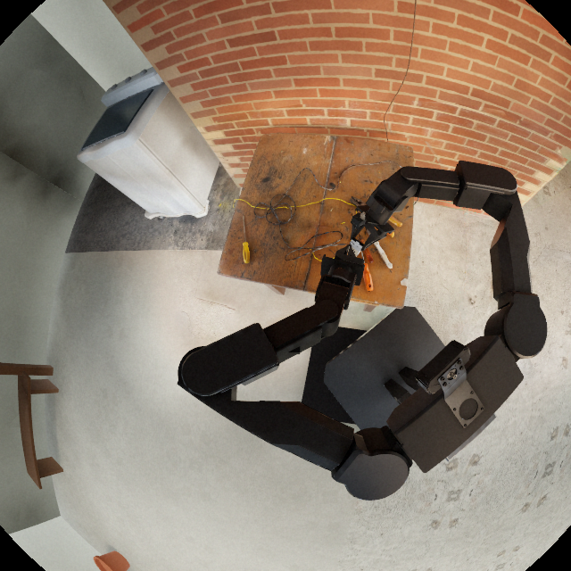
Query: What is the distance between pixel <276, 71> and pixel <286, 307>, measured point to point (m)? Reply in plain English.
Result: Looks like 1.3 m.
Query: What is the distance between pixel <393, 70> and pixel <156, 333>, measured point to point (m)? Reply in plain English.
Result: Looks like 2.1 m.
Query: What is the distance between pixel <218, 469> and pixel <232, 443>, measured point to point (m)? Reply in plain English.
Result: Looks like 0.3 m.
